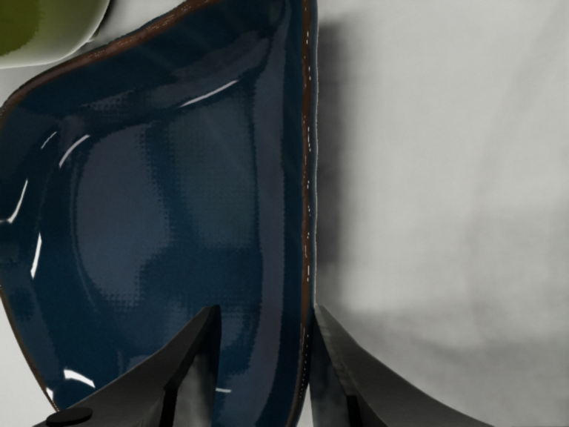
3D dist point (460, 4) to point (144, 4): 0.112 metres.
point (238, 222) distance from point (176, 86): 0.050 metres.
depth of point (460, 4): 0.119 metres.
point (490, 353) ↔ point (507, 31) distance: 0.088 metres.
